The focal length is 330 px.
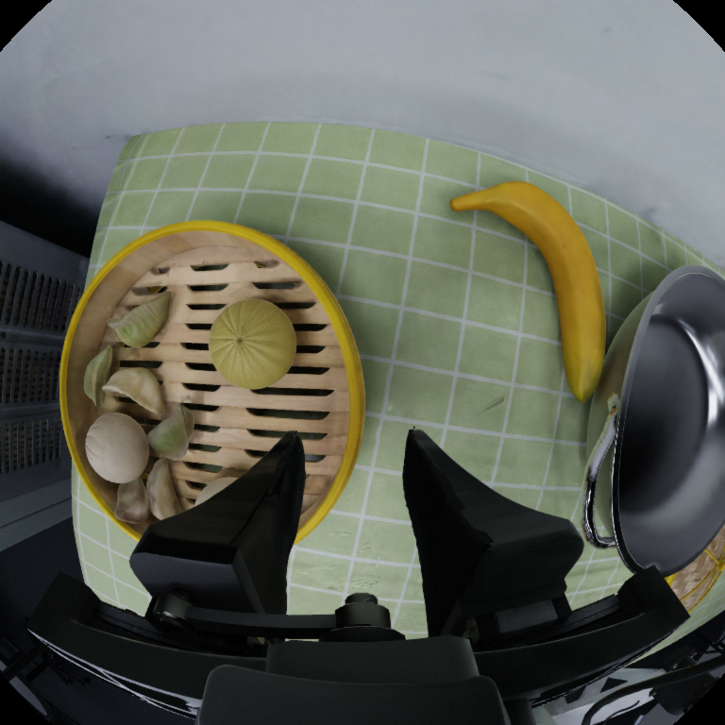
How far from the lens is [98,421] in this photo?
6.68 inches

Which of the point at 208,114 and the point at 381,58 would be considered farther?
the point at 208,114

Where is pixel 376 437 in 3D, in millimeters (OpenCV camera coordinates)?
(10, 54, 231)

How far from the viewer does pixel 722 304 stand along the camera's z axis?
0.18 metres

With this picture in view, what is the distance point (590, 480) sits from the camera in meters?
0.15

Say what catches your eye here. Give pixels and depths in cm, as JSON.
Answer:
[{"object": "round white bun", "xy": [112, 432], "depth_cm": 16.7}, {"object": "small pale green dumpling", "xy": [95, 370], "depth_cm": 18.0}, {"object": "yellow banana", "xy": [581, 341], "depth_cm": 20.2}, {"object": "small white dumpling", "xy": [134, 387], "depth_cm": 18.3}, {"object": "round pale green bun", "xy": [267, 348], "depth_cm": 16.8}]

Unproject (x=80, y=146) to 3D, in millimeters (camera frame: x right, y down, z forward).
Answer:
(-356, -273, 241)

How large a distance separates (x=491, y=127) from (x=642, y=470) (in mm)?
350

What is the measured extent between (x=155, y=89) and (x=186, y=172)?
0.10 m

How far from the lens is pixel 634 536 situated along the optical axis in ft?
0.69

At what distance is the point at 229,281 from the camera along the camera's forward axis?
0.679ft

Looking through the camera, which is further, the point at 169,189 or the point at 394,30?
the point at 169,189

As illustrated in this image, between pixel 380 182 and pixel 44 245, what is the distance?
1.528 feet

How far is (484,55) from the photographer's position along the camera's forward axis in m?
0.14

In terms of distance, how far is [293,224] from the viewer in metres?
0.24

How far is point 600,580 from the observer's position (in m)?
0.23

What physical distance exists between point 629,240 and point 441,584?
0.35 m
